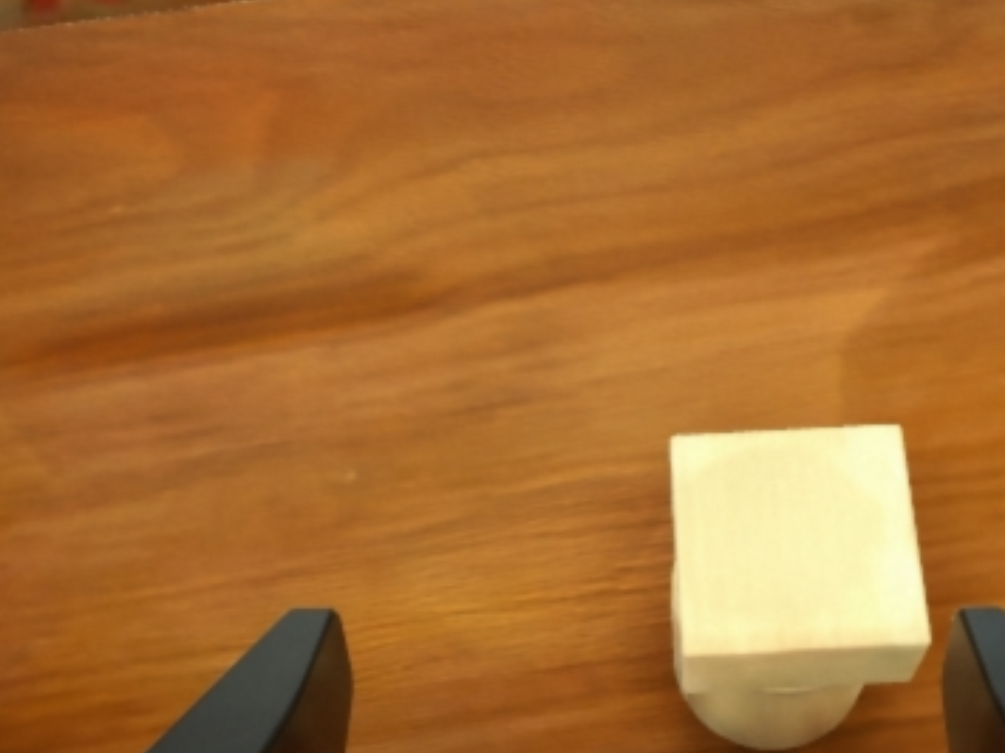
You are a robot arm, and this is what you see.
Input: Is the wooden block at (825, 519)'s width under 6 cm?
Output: Yes.
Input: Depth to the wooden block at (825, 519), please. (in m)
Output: 0.157
